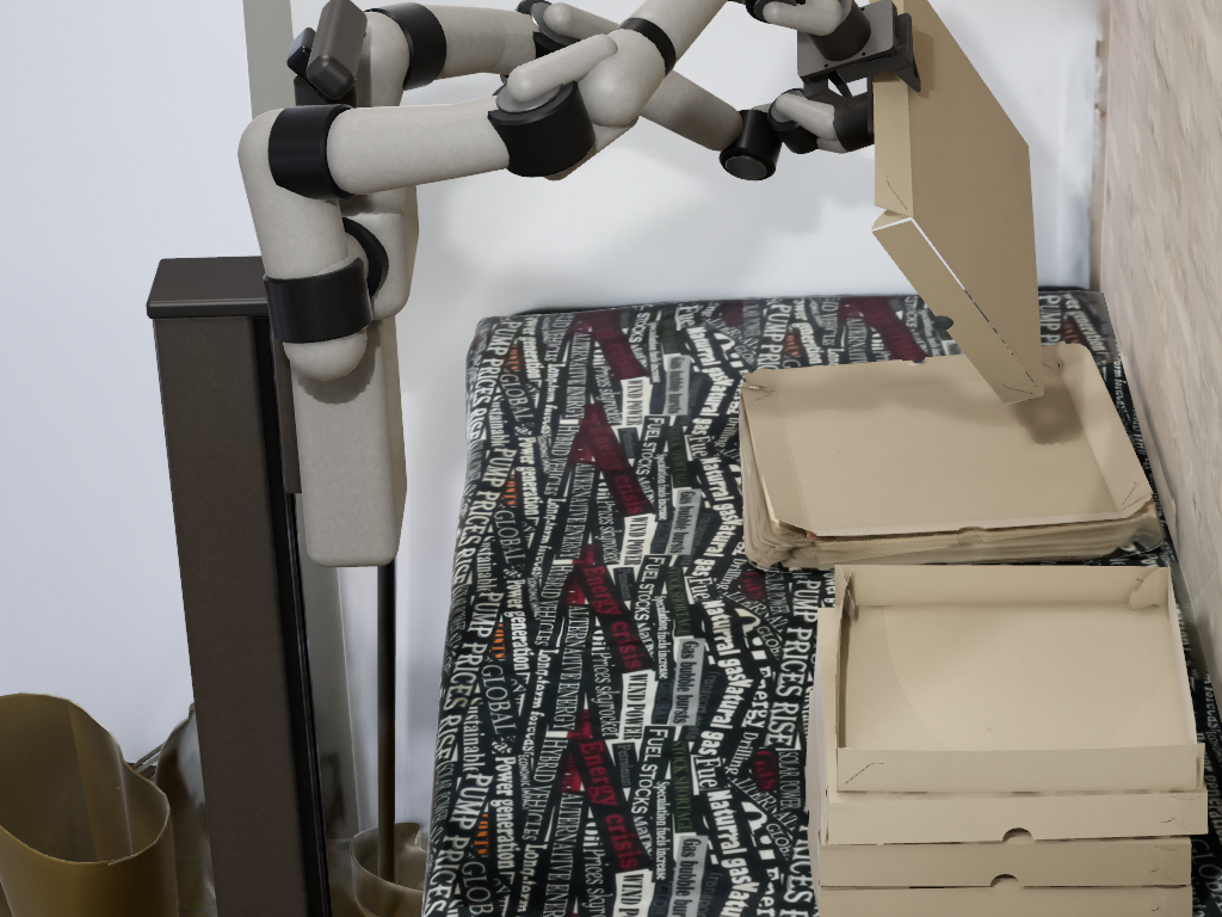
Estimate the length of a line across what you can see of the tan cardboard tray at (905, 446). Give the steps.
Physical size ~ 41.0 cm
Endpoints: (759, 460), (1123, 426)
Size in pixels = sqrt((1123 - 759)**2 + (460 - 426)**2) = 366 px
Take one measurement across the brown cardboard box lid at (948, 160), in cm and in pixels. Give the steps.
Physical size ~ 35.9 cm
Endpoints: (939, 17), (960, 348)
Size in pixels = sqrt((960 - 939)**2 + (348 - 17)**2) = 332 px
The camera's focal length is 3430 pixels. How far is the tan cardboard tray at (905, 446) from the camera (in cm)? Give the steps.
Distance from the camera = focal length * physical size / size in pixels = 3430 * 41.0 / 366 = 384.2 cm
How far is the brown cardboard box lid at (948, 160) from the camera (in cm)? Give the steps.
Distance from the camera = focal length * physical size / size in pixels = 3430 * 35.9 / 332 = 370.9 cm
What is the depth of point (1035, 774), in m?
3.028
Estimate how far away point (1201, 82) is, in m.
3.423
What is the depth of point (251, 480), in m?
3.458
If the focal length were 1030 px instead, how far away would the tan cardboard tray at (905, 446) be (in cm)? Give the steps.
Distance from the camera = focal length * physical size / size in pixels = 1030 * 41.0 / 366 = 115.4 cm
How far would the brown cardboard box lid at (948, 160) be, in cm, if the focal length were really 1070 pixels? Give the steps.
Distance from the camera = focal length * physical size / size in pixels = 1070 * 35.9 / 332 = 115.7 cm
